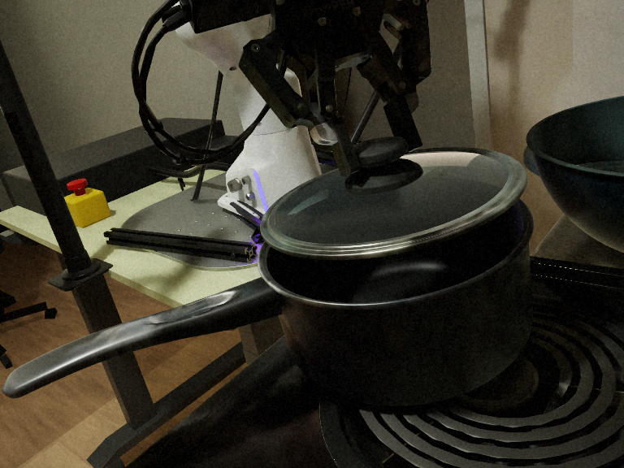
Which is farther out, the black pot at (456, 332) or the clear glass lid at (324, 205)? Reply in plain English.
The clear glass lid, I'd say.
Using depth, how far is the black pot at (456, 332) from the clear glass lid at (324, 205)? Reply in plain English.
Close to 12.1 centimeters.
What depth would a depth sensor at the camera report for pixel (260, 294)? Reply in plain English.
I'd estimate 35.6 centimeters.
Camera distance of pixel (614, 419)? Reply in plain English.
31.0 centimeters from the camera.
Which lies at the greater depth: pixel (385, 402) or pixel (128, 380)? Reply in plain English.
It's pixel (128, 380).
